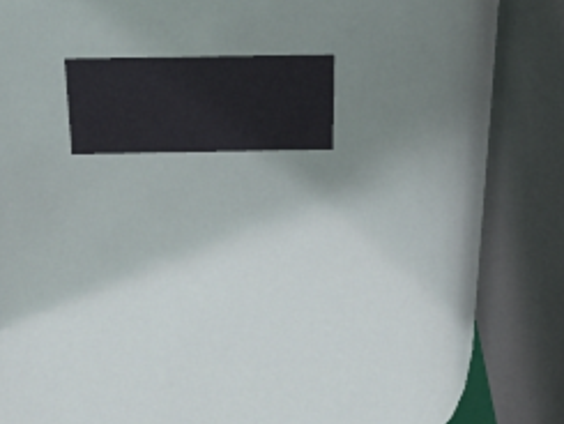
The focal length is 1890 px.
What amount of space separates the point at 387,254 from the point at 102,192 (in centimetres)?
1.3

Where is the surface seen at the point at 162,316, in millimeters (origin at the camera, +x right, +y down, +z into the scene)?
(-5, 5, 84)

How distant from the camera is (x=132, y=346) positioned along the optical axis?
84mm

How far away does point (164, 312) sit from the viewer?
0.083 meters

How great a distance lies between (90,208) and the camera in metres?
0.080

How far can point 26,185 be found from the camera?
0.259 feet

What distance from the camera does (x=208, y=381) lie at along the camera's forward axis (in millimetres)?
86

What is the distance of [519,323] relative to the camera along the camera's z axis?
0.238 ft

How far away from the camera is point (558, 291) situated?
0.063 meters

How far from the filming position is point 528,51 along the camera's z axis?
6.9 centimetres

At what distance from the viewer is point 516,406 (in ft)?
0.242

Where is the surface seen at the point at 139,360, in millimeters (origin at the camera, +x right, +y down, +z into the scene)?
(-6, 7, 85)

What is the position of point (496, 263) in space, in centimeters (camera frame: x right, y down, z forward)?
(0.9, 0.2, 7.9)

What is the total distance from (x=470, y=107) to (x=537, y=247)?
0.011 meters
